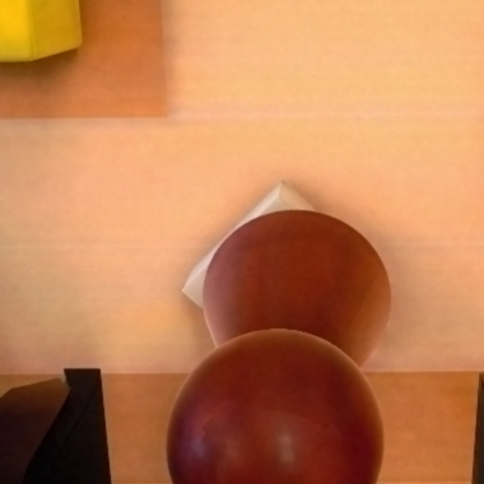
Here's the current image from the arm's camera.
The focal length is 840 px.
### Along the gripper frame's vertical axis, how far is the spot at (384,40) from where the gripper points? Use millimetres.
up: 53 millimetres

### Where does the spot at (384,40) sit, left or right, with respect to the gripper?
right

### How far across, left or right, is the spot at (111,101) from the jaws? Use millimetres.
left: 41 millimetres

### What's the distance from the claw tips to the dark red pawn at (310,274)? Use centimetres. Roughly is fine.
3 centimetres

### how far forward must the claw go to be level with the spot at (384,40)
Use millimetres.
66 millimetres

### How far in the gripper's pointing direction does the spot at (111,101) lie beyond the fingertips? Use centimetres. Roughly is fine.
7 centimetres

